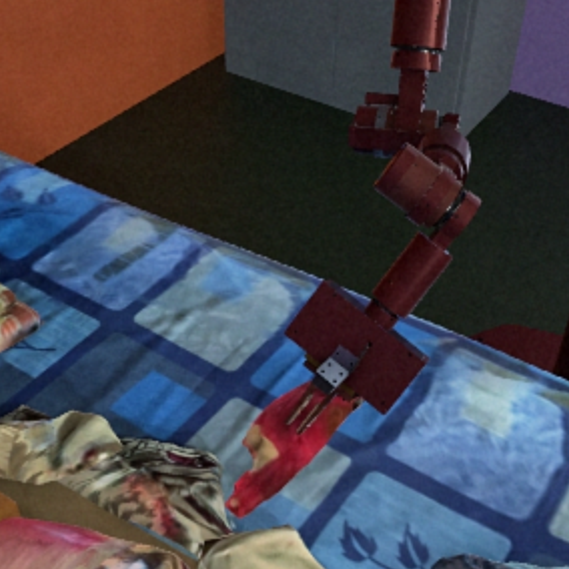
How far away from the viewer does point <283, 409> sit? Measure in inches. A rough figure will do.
About 40 inches.
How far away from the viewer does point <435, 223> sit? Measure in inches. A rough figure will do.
About 36 inches.
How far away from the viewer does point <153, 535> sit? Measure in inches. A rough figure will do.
About 38 inches.
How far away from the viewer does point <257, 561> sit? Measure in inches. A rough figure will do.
About 37 inches.
